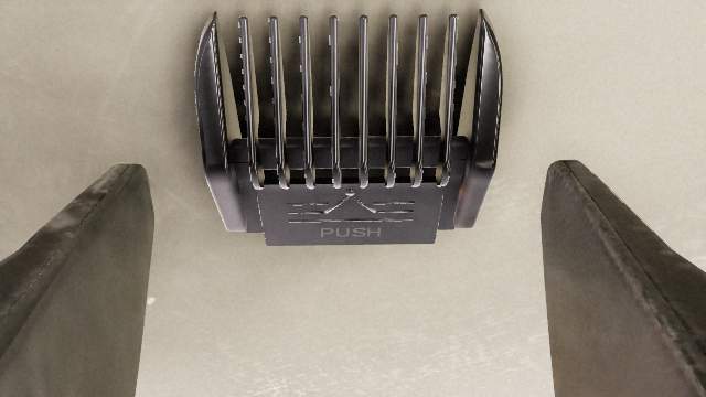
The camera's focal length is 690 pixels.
fingertips → the spot at pixel (403, 130):
1 inch
fingertip plane to the spot at pixel (488, 221):
1 inch
wrist-cam TCP alignment to the spot at pixel (413, 393):
1 inch right, 4 inches down
the black comb attachment horizontal side vs hand:
Left
